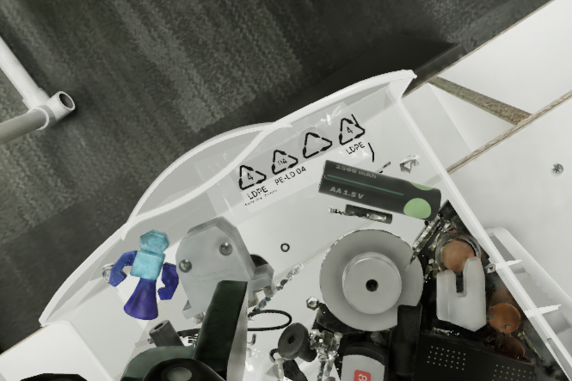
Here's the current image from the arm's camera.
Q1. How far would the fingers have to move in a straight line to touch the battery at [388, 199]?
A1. 93mm.

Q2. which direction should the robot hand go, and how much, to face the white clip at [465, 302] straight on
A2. Right: 35mm; down: 43mm.

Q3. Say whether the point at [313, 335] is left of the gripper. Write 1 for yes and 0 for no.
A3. 1

